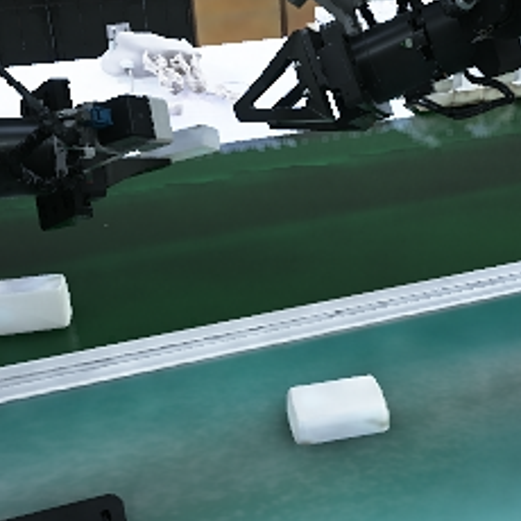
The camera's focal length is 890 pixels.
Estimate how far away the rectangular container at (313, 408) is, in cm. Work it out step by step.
Actual size ≈ 6.0 cm
Opposite edges: (287, 418), (384, 401)
Apparent size = √((384 − 287)² + (418 − 401)²) = 98 px
Distance from the camera = focal length × actual size ÷ apparent size = 890 × 6.0 ÷ 98 = 54.5 cm
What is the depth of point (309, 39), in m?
0.64
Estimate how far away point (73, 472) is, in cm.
52.1
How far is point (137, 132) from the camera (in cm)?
57.9
